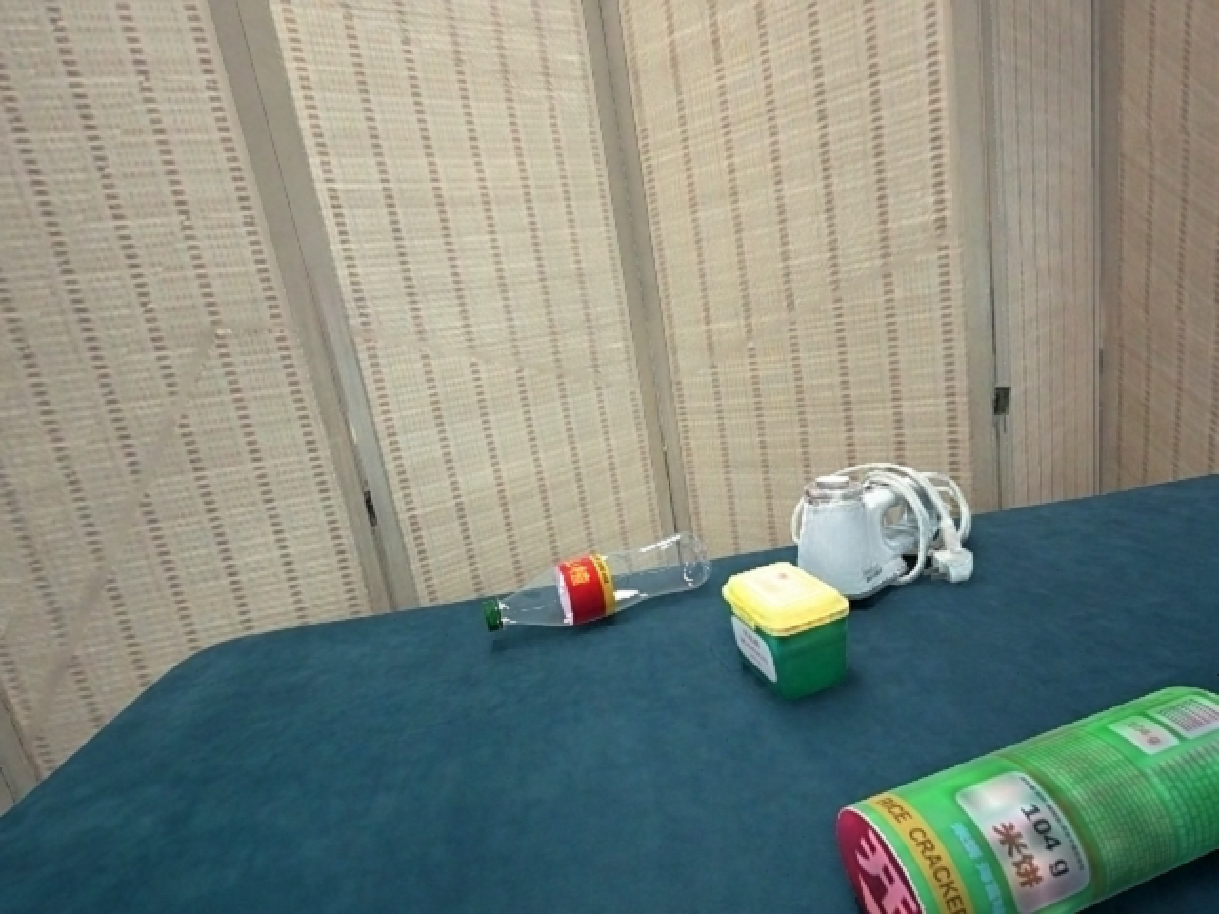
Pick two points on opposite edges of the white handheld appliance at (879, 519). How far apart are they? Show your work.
Actual size: about 12.4 cm
Opposite edges: (870, 464), (891, 584)
Size in pixels = sqrt((891 - 870)^2 + (584 - 464)^2) = 122 px
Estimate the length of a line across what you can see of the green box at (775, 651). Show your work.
Actual size: about 8.5 cm
Opposite edges: (737, 647), (845, 661)
Size in pixels = sqrt((845 - 737)^2 + (661 - 647)^2) = 109 px
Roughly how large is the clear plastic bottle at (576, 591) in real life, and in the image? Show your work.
Actual size: about 21.6 cm
Opposite edges: (497, 613), (704, 557)
Size in pixels = sqrt((704 - 497)^2 + (613 - 557)^2) = 214 px
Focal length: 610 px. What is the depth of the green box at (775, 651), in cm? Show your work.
Depth = focal length * actual size / size in pixels = 610 * 8.5 / 109 = 47.6 cm
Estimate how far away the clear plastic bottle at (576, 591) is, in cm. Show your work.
Depth = focal length * actual size / size in pixels = 610 * 21.6 / 214 = 61.6 cm
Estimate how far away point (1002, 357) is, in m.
0.781
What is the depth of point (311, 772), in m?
0.466
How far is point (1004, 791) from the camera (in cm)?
27.3
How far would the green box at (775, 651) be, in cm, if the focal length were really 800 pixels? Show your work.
Depth = focal length * actual size / size in pixels = 800 * 8.5 / 109 = 62.4 cm
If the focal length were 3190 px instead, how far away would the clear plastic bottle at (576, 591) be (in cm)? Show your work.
Depth = focal length * actual size / size in pixels = 3190 * 21.6 / 214 = 322.0 cm
